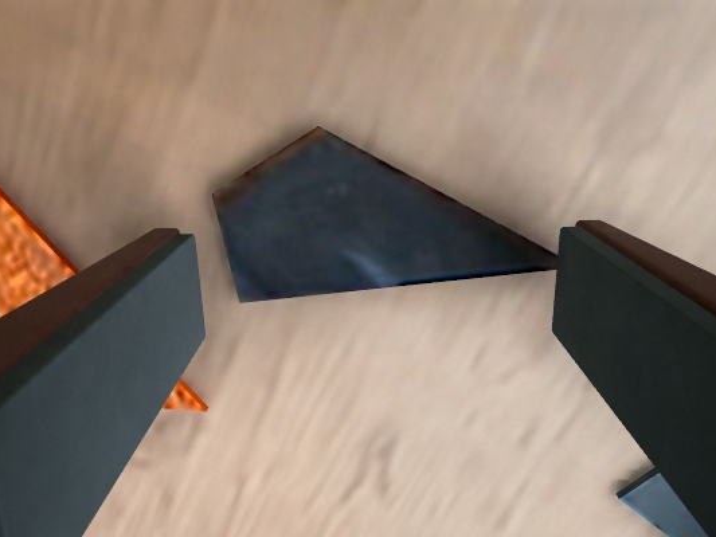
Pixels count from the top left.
(1) Guess how far the dark pointed shard near (x=289, y=200) is from the lens. [centimetres] Digits only.
Solution: 10.6
(2) Guess how far pixel (x=658, y=486) is from the lens. [centimetres] Digits only.
Solution: 12.3
(3) Guess how far pixel (x=124, y=286) is from the lens. [centimetres] Digits only.
Solution: 7.4
